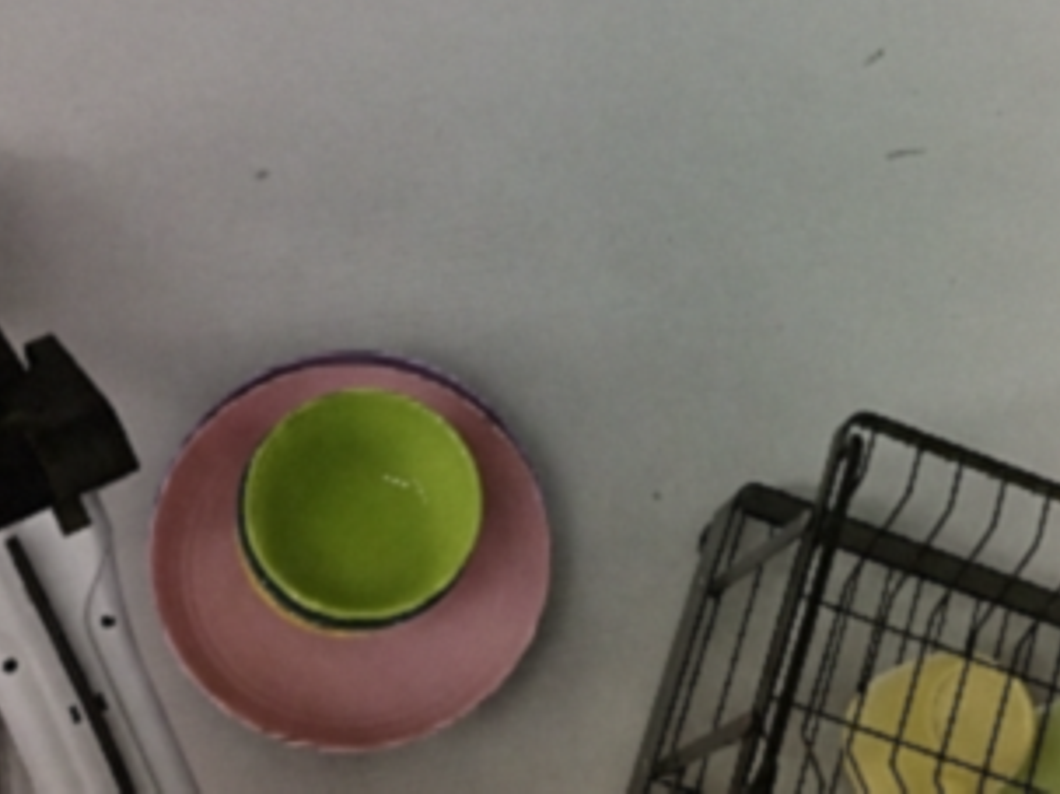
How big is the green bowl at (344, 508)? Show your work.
Real size: about 11.2 cm
Edge pixels: (244, 503), (481, 503)
Size in pixels = 481 - 244 = 237 px
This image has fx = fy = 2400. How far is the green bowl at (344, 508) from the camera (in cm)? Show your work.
Distance = focal length * real size / size in pixels = 2400 * 11.2 / 237 = 113.4 cm
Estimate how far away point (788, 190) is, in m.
1.400
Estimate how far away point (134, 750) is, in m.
0.822
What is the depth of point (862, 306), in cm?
138.9
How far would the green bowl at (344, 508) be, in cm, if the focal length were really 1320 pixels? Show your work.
Distance = focal length * real size / size in pixels = 1320 * 11.2 / 237 = 62.4 cm
